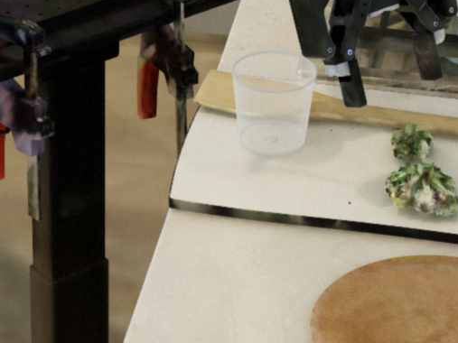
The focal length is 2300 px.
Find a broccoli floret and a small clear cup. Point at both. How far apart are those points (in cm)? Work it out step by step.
Broccoli floret: at (425, 194), depth ≈ 178.9 cm
Small clear cup: at (274, 76), depth ≈ 190.1 cm
Difference in the image plane ≈ 15.2 cm
Depth difference = 190.1 - 178.9 = 11.2 cm
Total distance = sqrt(difference in the image plane^2 + depth difference^2) = sqrt(15.2^2 + 11.2^2) = 18.9 cm
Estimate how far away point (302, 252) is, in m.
1.769
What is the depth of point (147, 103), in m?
2.654
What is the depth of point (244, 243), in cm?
177.7
